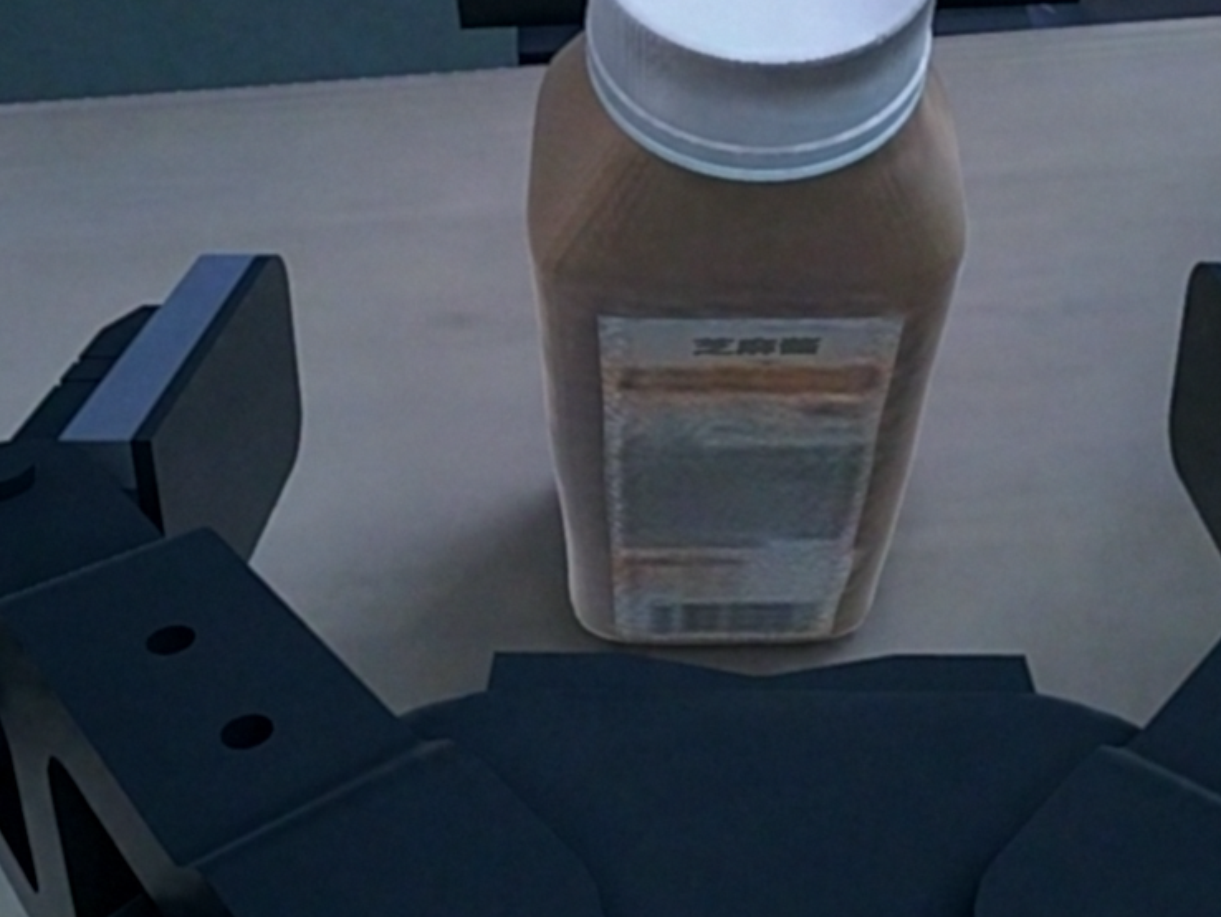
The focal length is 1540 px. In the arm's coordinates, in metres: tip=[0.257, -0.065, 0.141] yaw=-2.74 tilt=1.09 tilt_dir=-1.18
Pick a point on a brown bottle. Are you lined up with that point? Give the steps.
Brown bottle: at (695, 480)
Where the gripper would land if it went straight down: (702, 851)
Offset right in the image ≈ -0.003 m
Offset up in the image ≈ 0.033 m
Image right, in the arm's axes = (cos(yaw), sin(yaw)) = (cos(-2.74), sin(-2.74)) = (-0.920, -0.391)
Image up, in the arm's axes = (-sin(yaw), cos(yaw)) = (0.391, -0.920)
Move = offset right × image right + offset up × image up = -0.003 × (-0.920, -0.391) + 0.033 × (0.391, -0.920) = (0.016, -0.029) m
Goal = tip + move = (0.257, -0.065) + (0.016, -0.029) = (0.273, -0.094) m
Length of the move = √(0.016² + (-0.029)²) = 0.033 m
Lined up (within 0.02 m)? 0.033 ≥ 0.02, so no
